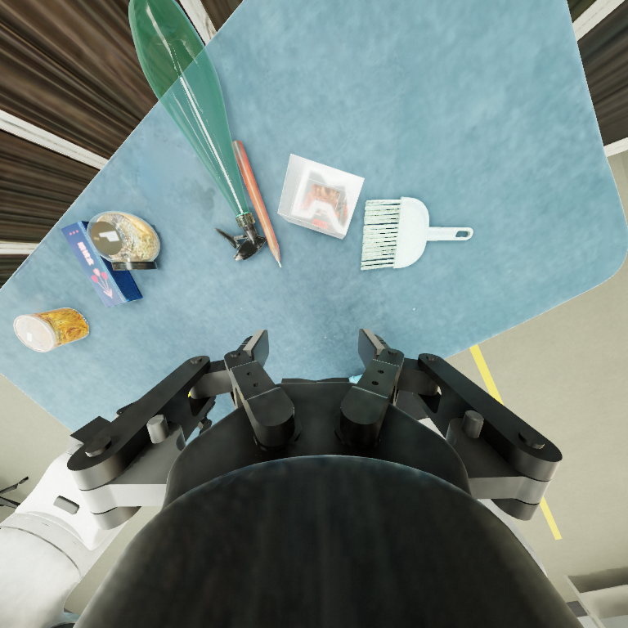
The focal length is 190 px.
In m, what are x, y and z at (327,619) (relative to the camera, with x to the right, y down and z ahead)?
(0.001, 0.024, 0.015)

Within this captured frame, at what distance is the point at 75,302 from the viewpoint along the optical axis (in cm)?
44.9

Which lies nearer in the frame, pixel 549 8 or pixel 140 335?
pixel 549 8

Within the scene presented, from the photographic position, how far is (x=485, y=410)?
0.222ft

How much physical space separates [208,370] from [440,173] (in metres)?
0.441

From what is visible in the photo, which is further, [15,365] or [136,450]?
[15,365]

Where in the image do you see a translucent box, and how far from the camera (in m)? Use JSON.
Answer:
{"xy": [307, 206], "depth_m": 0.284}

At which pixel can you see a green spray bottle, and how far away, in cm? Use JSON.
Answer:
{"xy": [193, 110], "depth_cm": 26.2}

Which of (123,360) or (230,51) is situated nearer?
(230,51)

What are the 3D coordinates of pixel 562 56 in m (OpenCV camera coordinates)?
(0.356, -0.367, 0.273)

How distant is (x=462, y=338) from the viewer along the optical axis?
408 mm

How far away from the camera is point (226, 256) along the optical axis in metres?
0.392

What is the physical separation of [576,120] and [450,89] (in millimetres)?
199

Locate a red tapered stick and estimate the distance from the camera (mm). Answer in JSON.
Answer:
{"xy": [248, 171], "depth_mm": 328}

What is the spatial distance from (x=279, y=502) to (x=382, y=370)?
69 millimetres

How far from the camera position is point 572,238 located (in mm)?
338

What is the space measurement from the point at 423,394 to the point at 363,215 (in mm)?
337

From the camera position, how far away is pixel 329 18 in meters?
0.278

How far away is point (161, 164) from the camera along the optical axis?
1.150ft

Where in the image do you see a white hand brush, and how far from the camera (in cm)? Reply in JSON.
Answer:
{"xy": [419, 222], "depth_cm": 33.9}

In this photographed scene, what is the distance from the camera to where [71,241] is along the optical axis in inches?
14.46
